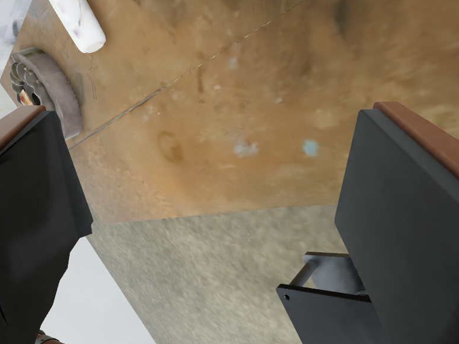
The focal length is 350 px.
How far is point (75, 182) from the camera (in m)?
0.068
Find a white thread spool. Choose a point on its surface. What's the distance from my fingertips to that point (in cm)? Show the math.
Where the fingertips would meet: pixel (210, 171), depth ≈ 6.9 cm
White thread spool: pixel (83, 33), depth ≈ 37.1 cm
Forward = object depth − fingertip depth = 37.1 − 6.9 = 30.2 cm
Right of the fingertips ≈ -13.5 cm
Down from the fingertips ≈ -16.4 cm
Total distance = √(forward² + right² + down²) = √(30.2² + (-13.5)² + (-16.4)²) = 36.9 cm
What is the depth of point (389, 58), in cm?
21.8
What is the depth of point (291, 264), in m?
1.159
